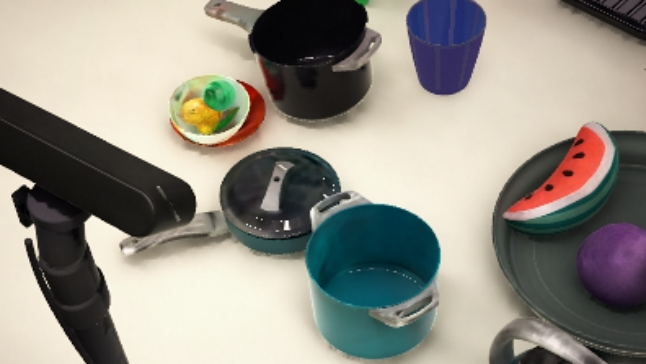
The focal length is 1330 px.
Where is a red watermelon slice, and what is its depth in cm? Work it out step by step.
Location: (532, 217)
Edge pixels: (530, 234), (614, 142)
Size in pixels = √((614 − 530)² + (234 − 142)²) = 125 px
Actual size ≈ 11.5 cm
Depth = focal length × actual size / size in pixels = 1330 × 11.5 / 125 = 122.4 cm
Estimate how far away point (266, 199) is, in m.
1.21
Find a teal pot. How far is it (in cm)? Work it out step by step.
Location: (385, 275)
Edge pixels: (372, 202), (372, 358)
Size in pixels = 358 − 202 = 156 px
Actual size ≈ 13.4 cm
Depth = focal length × actual size / size in pixels = 1330 × 13.4 / 156 = 114.2 cm
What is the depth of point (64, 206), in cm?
76.8
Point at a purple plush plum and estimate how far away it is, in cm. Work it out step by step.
Location: (615, 258)
Edge pixels: (622, 224), (622, 306)
Size in pixels = 306 − 224 = 82 px
Actual size ≈ 7.0 cm
Depth = focal length × actual size / size in pixels = 1330 × 7.0 / 82 = 113.5 cm
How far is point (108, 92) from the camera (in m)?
1.38
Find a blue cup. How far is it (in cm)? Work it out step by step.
Location: (444, 28)
Edge pixels: (409, 47), (480, 47)
Size in pixels = 480 − 409 = 71 px
Actual size ≈ 6.9 cm
Depth = focal length × actual size / size in pixels = 1330 × 6.9 / 71 = 129.3 cm
